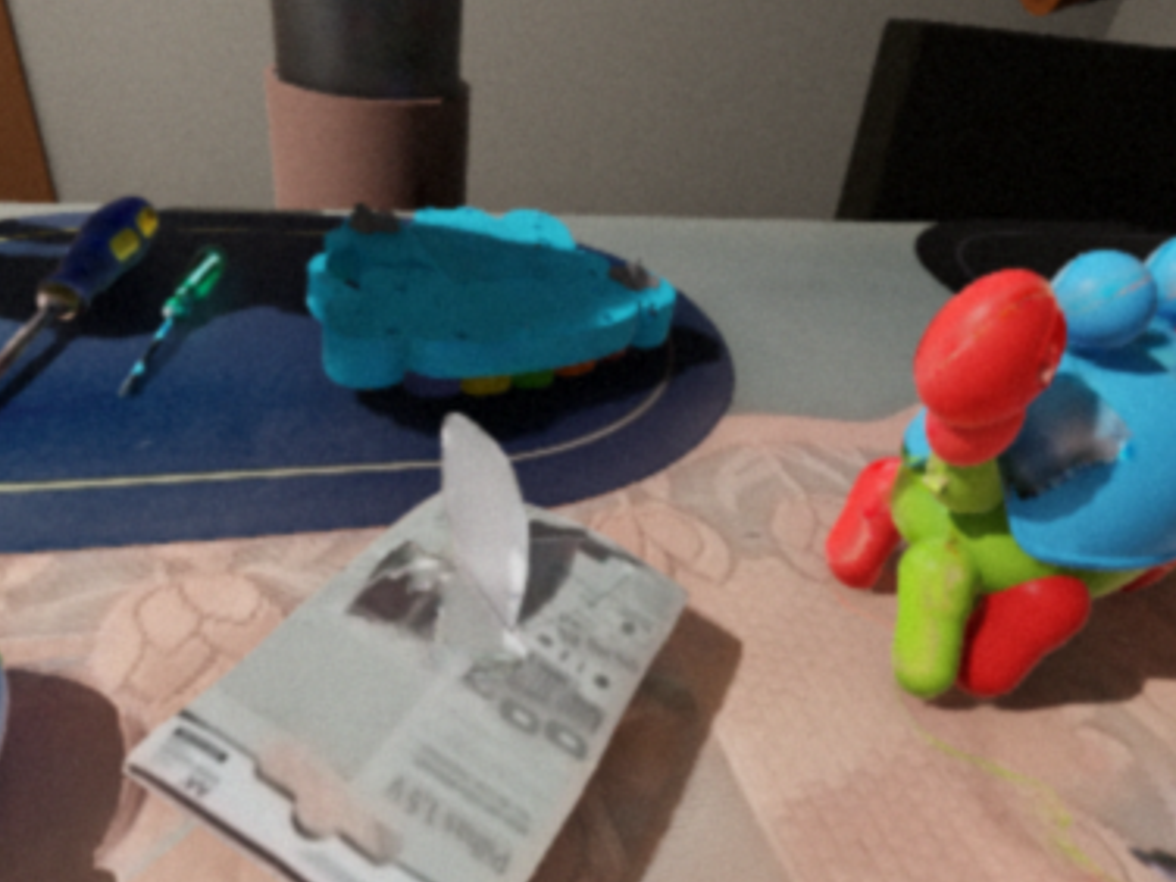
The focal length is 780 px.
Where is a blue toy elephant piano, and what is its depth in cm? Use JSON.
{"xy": [405, 333], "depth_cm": 31.3}
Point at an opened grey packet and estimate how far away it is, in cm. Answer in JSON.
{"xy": [373, 702], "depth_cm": 18.2}
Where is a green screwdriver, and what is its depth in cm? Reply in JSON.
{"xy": [198, 283], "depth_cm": 37.7}
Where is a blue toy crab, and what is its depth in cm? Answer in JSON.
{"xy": [1018, 473], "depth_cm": 21.1}
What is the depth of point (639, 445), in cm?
33.0
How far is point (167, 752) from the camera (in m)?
0.169
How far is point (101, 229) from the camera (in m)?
0.382
